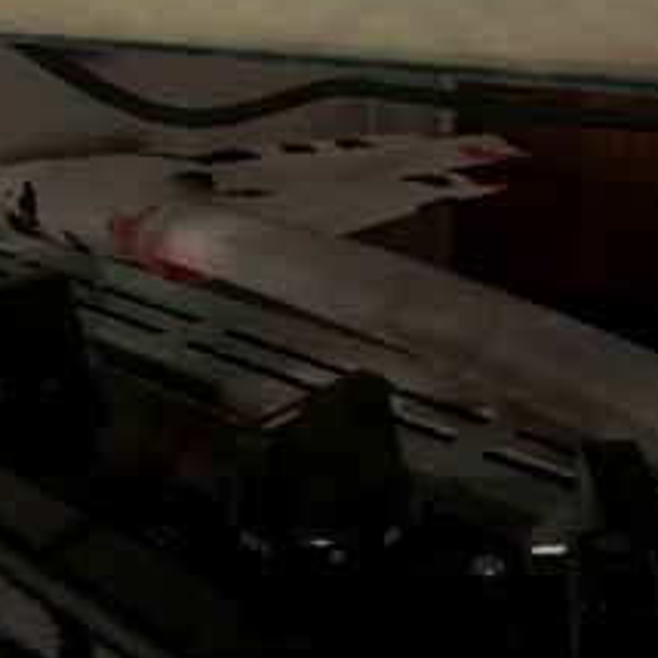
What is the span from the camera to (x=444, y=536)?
0.242 metres

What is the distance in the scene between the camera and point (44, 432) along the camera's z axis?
0.314 m

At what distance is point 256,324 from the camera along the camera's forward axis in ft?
1.334

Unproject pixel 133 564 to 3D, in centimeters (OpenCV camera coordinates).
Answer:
(-4.4, 5.6, 22.0)

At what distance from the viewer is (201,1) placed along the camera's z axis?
0.146 metres

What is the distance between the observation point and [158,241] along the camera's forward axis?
0.350m

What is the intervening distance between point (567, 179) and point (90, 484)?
0.629m

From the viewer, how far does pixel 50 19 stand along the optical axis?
0.177m

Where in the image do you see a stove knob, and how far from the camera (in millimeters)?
(23, 327), 335 millimeters

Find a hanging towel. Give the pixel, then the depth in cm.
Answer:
[256, 179], 39.5 cm

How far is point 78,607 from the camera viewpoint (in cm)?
20.8

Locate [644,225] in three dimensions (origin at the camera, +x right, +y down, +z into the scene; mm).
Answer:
(237, -78, 618)

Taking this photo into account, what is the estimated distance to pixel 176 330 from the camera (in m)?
0.400
